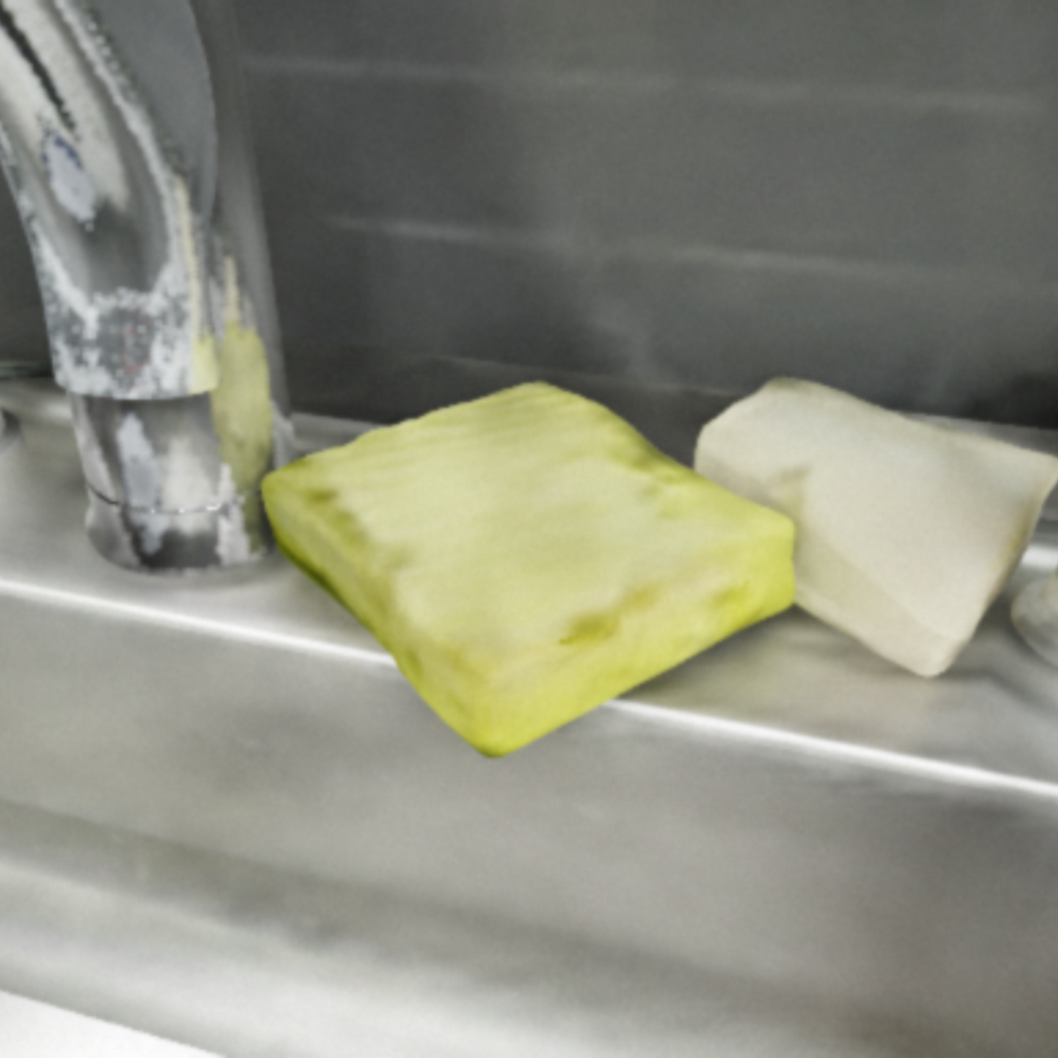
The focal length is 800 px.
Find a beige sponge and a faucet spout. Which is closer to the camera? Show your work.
Beige sponge: pixel (951, 497), depth: about 17.9 cm
Faucet spout: pixel (108, 166), depth: about 13.5 cm
Comparison: 13.5 < 17.9
Closer to the camera: faucet spout
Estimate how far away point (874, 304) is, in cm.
25.7
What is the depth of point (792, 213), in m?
0.25
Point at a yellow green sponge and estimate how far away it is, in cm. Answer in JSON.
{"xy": [491, 585], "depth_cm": 15.5}
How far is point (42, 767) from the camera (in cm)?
22.8
